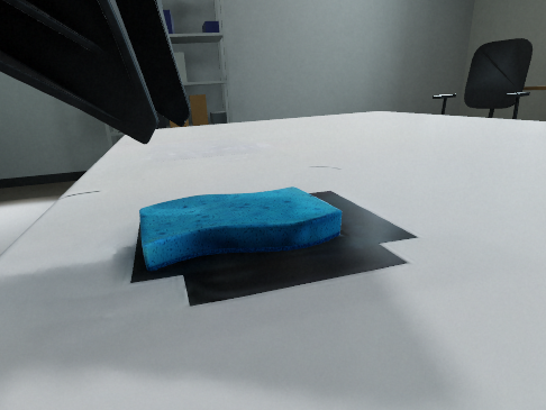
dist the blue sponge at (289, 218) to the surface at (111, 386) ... 115 mm
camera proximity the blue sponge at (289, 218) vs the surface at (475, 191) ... the blue sponge at (289, 218)
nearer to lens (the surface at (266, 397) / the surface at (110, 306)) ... the surface at (266, 397)
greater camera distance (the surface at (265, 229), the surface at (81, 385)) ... the surface at (265, 229)
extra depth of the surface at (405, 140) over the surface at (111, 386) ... 423 mm
